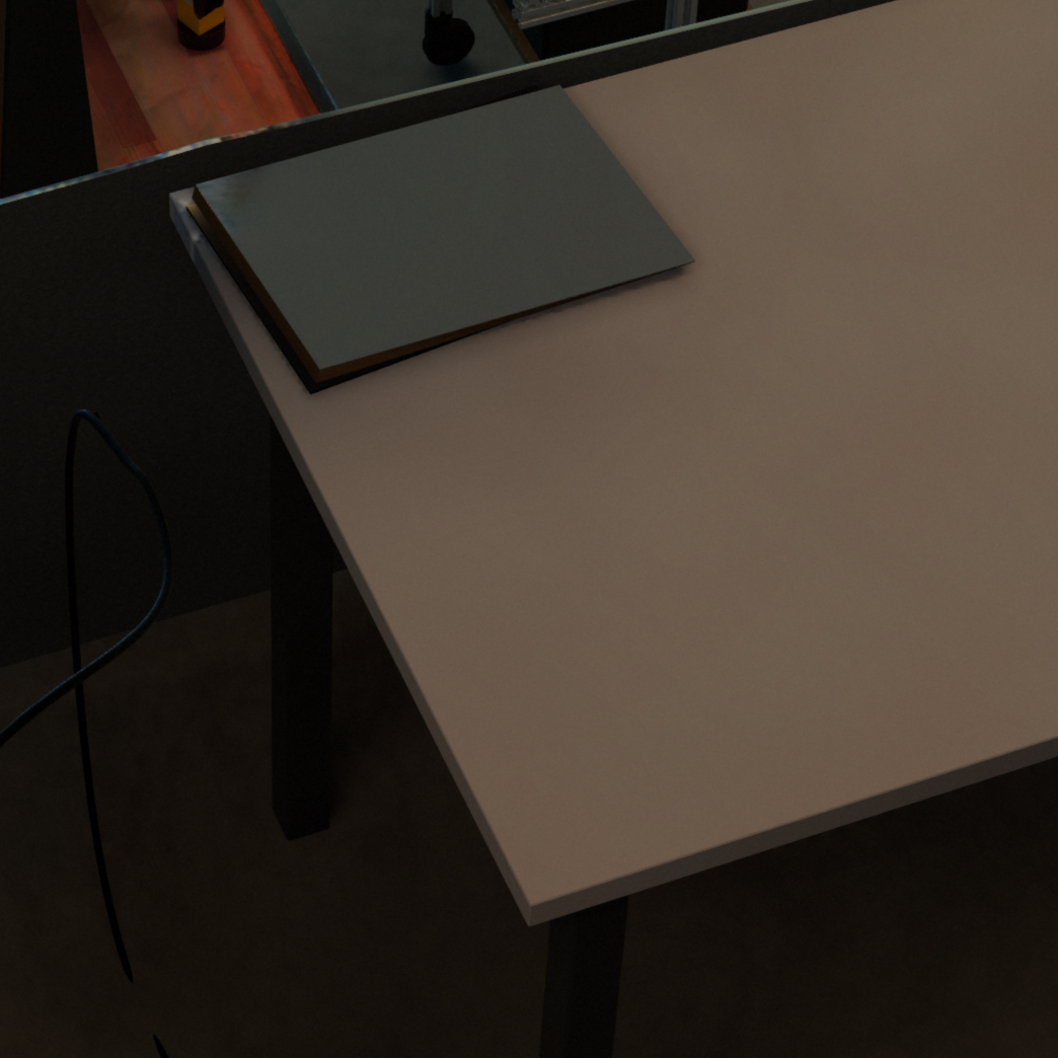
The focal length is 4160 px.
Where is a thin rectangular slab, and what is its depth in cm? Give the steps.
Pixel: (534, 168)
Endpoints: (243, 293), (620, 162)
Size in pixels = √((620 - 243)² + (293 - 162)²) = 399 px
True size ≈ 31.1 cm
Depth = focal length × true size / size in pixels = 4160 × 31.1 / 399 = 324.3 cm
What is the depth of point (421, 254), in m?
3.083
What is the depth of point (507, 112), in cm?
318.5
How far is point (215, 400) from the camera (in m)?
3.475
